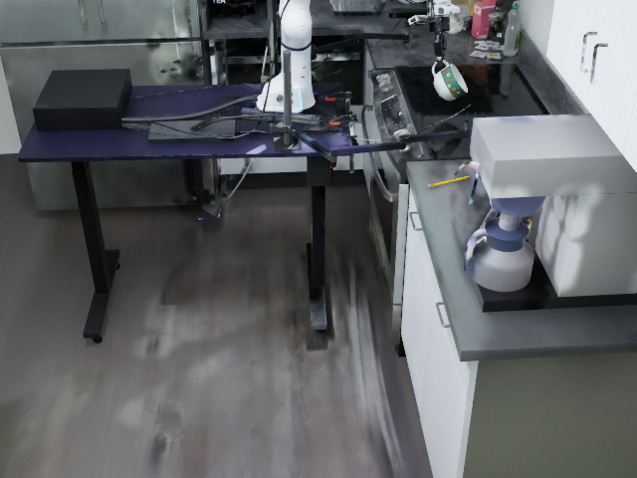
Work out how far the oven door at (381, 185) is from the camera's viewpoint. Tell me briefly.
Looks like 299 cm.
Camera-to-spot at pixel (291, 447) range? Tell me briefly.
Roughly 298 cm from the viewpoint.
Is the spot at pixel (395, 370) nearer the camera than the spot at pixel (431, 178), or is it the reverse? Answer in a sentence.
The spot at pixel (431, 178) is closer to the camera.
From where the camera is, is the spot at pixel (150, 475) the more distant one compared to the dish soap bottle at (514, 26)? (Y/N)
N
The oven door at (381, 185) and the dish soap bottle at (514, 26): distance? Tell me briefly.
Approximately 107 cm.
Check whether the distance from the camera to the spot at pixel (225, 373) exceeds 100 cm. (Y/N)
Y
Length of the straight line joining the spot at pixel (207, 442) and the spot at pixel (291, 447)? Tell me briefly.
About 31 cm, straight-line.
